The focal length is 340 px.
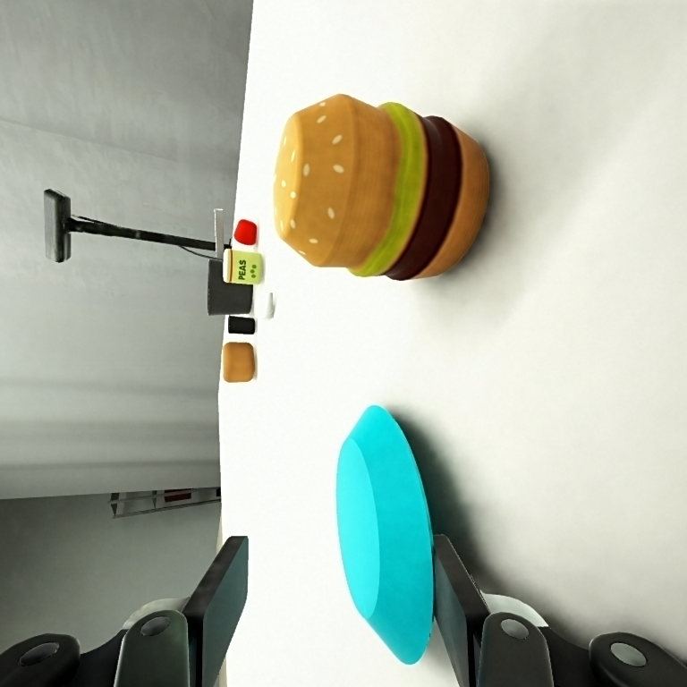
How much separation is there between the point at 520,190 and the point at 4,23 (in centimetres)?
166.7

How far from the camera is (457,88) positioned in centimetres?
12.1

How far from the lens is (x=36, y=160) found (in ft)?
4.15

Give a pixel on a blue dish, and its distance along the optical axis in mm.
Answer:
[381, 544], 113 mm

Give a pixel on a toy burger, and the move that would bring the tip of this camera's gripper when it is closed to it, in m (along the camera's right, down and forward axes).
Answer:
(329, 153), offset (-0.002, -0.123, -0.032)

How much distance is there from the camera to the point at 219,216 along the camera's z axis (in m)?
0.53

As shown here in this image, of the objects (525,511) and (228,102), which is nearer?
(525,511)

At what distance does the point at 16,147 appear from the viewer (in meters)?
1.23

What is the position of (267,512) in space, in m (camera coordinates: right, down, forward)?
(-0.095, 0.212, 0.430)

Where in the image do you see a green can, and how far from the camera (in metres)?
[235,261], 0.463 metres

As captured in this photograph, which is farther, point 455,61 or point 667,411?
point 455,61

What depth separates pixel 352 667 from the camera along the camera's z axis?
194mm

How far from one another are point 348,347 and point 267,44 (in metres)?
0.52

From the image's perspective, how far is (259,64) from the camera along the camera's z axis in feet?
1.77

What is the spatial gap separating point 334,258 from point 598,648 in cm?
10.6

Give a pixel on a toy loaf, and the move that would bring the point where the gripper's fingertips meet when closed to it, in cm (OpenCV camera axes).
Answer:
[233, 367], offset (-16.3, -3.9, 39.4)

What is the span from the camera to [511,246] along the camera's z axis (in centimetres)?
9.9

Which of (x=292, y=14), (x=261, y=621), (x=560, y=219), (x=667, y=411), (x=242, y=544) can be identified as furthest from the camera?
(x=261, y=621)

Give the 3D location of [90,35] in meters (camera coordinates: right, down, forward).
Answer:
(-0.789, -0.963, 1.066)

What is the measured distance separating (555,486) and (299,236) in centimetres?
9.5

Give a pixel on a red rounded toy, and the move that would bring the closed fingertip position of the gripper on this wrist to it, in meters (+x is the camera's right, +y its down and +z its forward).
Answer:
(244, 235), offset (-0.149, -0.240, 0.404)

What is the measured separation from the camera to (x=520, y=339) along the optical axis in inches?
3.77
